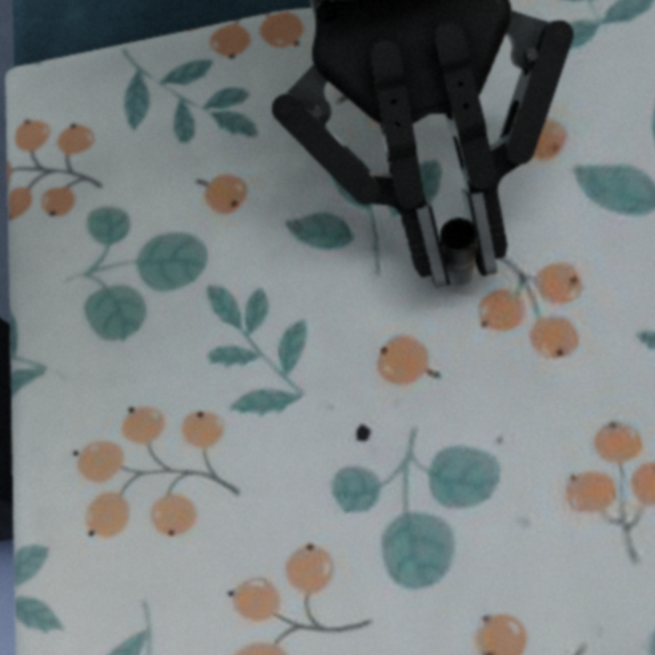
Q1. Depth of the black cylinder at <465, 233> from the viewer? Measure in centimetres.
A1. approximately 41.5 cm

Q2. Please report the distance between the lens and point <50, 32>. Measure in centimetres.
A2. approximately 53.9 cm

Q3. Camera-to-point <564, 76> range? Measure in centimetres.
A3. approximately 48.4 cm

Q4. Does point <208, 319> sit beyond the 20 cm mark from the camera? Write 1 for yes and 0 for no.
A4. 1

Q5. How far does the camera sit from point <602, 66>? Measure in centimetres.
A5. approximately 48.3 cm

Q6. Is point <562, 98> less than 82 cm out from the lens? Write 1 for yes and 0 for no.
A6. 1

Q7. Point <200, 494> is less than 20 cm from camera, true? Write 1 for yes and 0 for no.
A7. 0

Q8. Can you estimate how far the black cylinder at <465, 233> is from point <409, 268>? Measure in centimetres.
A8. approximately 5.4 cm

